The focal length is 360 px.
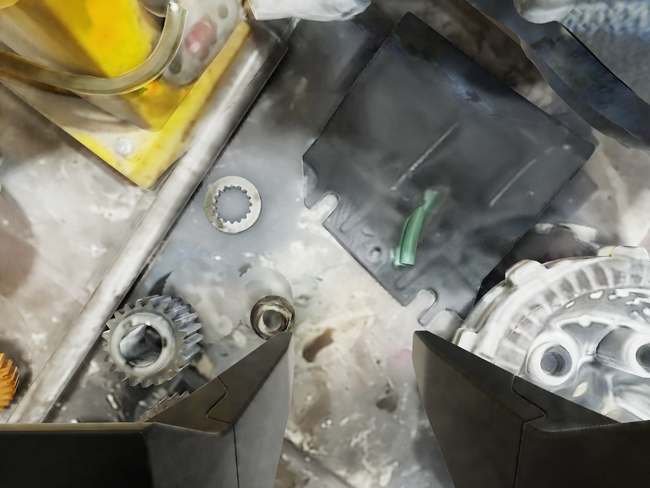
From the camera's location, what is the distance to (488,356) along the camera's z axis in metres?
0.141

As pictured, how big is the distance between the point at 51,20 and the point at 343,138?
0.372ft

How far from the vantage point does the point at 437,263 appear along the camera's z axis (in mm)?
169

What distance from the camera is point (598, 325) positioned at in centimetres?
15.0

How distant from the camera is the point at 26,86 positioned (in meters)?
0.162

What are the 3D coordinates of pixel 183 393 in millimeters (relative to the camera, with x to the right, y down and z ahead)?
(-66, 69, 165)

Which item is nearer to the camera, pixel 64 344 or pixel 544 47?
pixel 544 47

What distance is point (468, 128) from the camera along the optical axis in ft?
0.553

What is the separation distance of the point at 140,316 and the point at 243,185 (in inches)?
2.91

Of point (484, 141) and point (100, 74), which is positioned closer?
point (100, 74)

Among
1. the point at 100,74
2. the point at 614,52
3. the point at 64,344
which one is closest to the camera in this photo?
the point at 614,52

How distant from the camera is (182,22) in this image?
130 millimetres

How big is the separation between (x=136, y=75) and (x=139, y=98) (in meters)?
0.013

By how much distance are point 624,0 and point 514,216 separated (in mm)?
107

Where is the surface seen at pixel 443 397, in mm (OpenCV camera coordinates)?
(28, 36, 84)

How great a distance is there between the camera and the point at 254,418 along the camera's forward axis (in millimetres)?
66

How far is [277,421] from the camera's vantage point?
0.083m

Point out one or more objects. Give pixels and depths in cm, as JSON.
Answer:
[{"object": "small thick gear", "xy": [148, 369], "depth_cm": 15.1}, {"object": "flange nut", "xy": [255, 321], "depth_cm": 16.5}, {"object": "steel rod", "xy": [27, 411], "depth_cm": 15.9}, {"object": "small splined ring", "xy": [254, 193], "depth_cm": 17.2}, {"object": "dark grey flat plate", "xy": [389, 131], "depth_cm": 16.7}]
